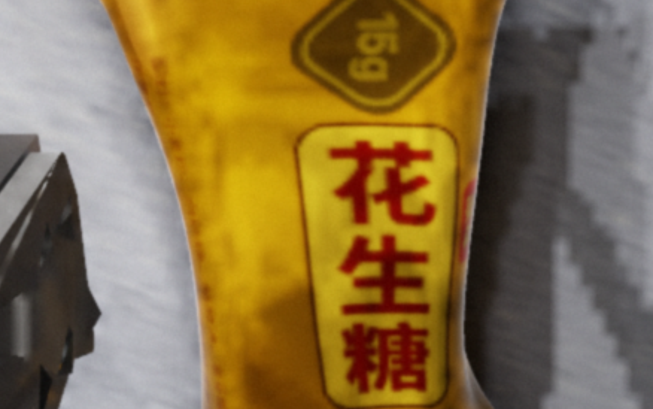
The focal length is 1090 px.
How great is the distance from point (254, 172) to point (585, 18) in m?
0.038

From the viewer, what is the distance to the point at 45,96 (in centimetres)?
11.3

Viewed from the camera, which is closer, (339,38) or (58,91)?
(339,38)

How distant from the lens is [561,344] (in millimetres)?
124

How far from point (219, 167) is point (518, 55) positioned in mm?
34

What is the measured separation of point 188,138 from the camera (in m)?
0.093

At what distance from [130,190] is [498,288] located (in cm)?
4.2

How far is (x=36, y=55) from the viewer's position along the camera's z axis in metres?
0.111

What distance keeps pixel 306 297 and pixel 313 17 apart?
0.025 meters

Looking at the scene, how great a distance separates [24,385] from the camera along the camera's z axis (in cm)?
6.2

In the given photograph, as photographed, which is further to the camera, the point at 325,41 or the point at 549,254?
the point at 549,254

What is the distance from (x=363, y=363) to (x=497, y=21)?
0.111 ft

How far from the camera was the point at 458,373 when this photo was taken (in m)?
0.104

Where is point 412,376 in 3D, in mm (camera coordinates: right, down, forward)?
(8, 16, 102)

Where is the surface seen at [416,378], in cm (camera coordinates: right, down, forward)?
(0.9, 1.6, 10.2)

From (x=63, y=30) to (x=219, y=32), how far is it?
25mm

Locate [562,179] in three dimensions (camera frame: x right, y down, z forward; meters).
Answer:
(0.025, -0.003, 0.115)

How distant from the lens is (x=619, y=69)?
0.109 m

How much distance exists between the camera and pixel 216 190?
94mm

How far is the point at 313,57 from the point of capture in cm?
9.1

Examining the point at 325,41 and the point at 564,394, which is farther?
the point at 564,394
